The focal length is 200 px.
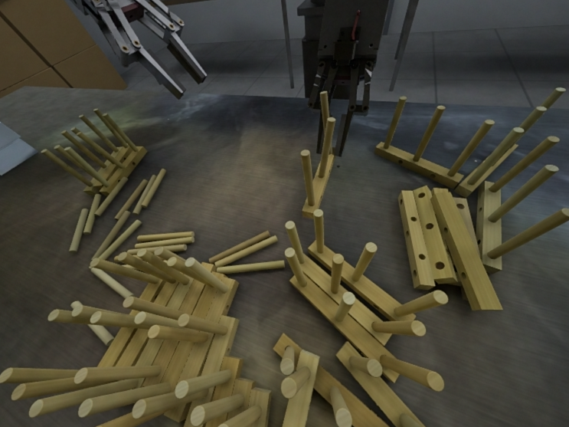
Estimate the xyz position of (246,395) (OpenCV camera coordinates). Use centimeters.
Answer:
(-3.6, 17.4, 19.4)

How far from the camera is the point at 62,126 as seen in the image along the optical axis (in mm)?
625

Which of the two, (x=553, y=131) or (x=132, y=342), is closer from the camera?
(x=132, y=342)

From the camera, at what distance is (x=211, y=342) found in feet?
0.74

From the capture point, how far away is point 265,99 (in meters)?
0.54

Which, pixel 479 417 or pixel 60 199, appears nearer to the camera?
pixel 479 417

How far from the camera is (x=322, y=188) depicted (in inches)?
11.20

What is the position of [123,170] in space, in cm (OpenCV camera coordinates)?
(-33.6, -9.1, 42.6)

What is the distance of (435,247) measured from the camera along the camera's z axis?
0.23 m

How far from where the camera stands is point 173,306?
25.2 cm

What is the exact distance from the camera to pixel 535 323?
0.20 meters

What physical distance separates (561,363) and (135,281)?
488 mm

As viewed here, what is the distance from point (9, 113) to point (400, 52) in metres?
2.27

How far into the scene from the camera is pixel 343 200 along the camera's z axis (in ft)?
1.05

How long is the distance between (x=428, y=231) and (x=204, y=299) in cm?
29.2

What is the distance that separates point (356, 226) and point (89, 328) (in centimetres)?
38.5

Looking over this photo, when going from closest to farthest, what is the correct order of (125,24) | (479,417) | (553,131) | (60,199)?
(479,417) < (125,24) < (553,131) < (60,199)
